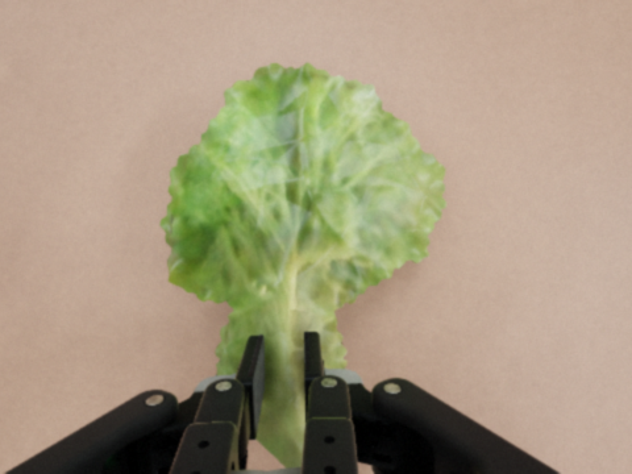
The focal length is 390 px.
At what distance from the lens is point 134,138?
23.4 centimetres

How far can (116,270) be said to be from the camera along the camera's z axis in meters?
0.227

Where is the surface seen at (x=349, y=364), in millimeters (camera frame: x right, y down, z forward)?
(20, 74, 225)

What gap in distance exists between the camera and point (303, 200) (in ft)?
0.538

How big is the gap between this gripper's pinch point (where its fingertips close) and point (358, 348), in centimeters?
7.4

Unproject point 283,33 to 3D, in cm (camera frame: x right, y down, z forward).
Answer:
(-2.0, -12.6, 24.1)

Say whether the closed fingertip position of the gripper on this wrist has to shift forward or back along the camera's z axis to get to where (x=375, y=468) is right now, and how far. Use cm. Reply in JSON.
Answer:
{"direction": "back", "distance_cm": 5.0}

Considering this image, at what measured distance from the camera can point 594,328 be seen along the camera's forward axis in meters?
0.229

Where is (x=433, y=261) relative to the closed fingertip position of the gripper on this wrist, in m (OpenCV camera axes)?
(0.083, -0.036, 0.067)

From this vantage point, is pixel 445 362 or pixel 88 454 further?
pixel 445 362

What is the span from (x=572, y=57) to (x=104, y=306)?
0.323m

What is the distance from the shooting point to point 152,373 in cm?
22.3

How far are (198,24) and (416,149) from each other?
163mm

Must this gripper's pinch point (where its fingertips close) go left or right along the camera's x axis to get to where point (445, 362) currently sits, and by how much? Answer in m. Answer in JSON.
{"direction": "right", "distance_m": 0.089}

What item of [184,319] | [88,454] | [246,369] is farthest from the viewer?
[184,319]

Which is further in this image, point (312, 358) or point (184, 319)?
point (184, 319)

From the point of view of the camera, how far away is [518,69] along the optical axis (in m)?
0.242

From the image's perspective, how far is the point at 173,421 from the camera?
10.9cm

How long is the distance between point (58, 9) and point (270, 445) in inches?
10.93

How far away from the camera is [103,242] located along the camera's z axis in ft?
0.749

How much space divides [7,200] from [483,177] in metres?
0.284

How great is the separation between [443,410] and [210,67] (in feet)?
0.739

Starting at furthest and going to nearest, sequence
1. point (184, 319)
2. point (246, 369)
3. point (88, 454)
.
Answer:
point (184, 319) → point (246, 369) → point (88, 454)

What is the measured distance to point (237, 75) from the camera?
23.9 cm

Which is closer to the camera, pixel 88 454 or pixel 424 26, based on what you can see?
pixel 88 454

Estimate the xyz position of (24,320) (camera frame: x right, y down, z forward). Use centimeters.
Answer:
(-16.7, 4.8, 22.4)

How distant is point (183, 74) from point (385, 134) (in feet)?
0.460
